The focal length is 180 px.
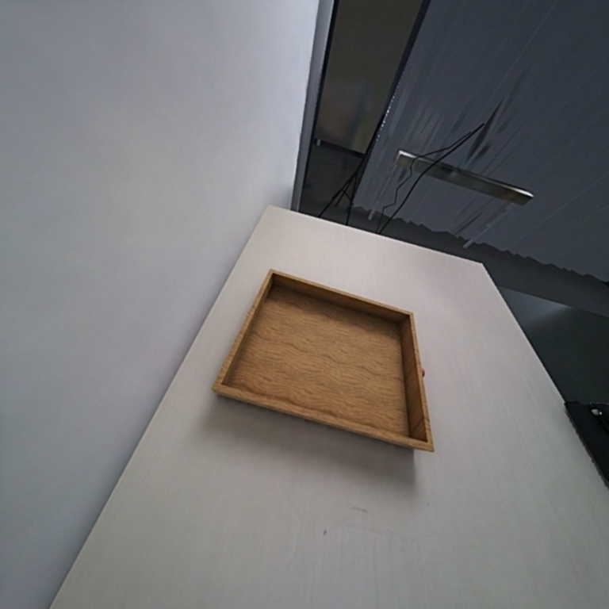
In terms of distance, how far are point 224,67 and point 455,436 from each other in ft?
1.887

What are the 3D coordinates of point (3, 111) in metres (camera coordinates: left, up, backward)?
(0.124, 0.079, -0.075)

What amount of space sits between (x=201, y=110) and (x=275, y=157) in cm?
37.1

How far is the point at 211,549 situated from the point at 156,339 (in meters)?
0.216

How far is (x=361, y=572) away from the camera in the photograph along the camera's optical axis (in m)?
0.190

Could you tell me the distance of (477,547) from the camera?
8.57 inches

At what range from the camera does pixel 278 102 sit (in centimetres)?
41.0

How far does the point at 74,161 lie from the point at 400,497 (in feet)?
1.396

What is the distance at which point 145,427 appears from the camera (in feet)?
0.711

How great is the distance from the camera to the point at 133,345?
17.0cm

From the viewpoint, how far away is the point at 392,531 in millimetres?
211

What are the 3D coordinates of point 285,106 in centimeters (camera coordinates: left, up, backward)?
(5.0, 50.8, -46.6)

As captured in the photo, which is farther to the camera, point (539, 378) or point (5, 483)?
point (539, 378)

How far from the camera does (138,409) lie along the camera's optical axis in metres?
0.197

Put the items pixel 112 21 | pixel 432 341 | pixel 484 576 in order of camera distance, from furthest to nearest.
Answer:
pixel 432 341, pixel 484 576, pixel 112 21

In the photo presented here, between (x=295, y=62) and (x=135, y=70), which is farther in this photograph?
(x=295, y=62)

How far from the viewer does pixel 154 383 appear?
213mm
